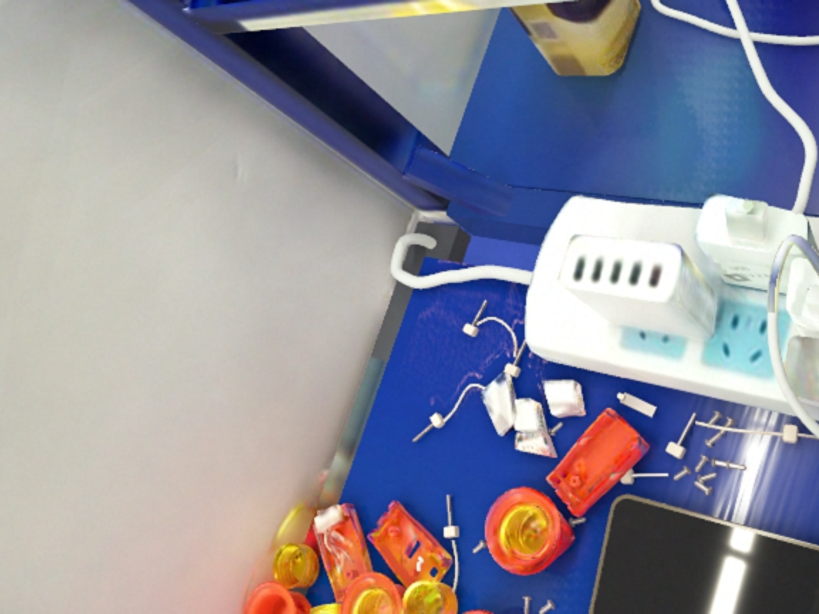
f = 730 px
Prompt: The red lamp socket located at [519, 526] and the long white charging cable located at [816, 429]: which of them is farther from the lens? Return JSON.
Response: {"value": "red lamp socket"}

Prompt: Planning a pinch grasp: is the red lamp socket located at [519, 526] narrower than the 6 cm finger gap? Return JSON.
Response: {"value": true}

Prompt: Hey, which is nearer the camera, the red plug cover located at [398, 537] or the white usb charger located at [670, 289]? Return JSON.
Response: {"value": "white usb charger"}

